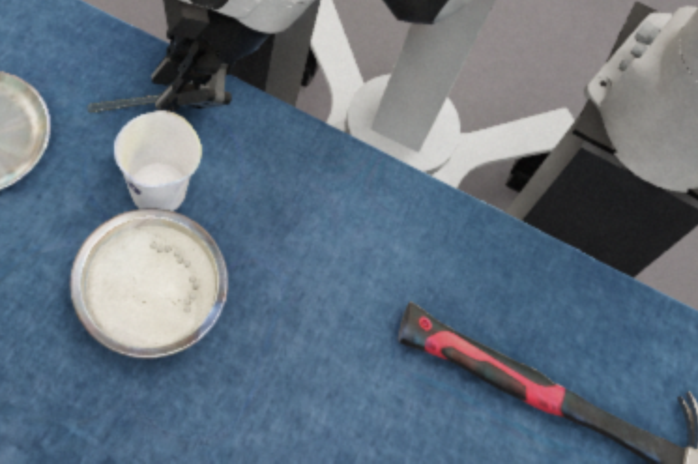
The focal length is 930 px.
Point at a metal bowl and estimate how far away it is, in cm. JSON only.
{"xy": [105, 236], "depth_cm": 83.3}
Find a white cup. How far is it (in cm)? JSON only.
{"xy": [156, 163], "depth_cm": 90.6}
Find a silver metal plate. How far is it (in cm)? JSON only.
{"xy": [10, 126], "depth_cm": 91.9}
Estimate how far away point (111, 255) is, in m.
0.838
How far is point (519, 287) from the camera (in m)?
0.876
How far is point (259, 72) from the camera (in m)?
1.196
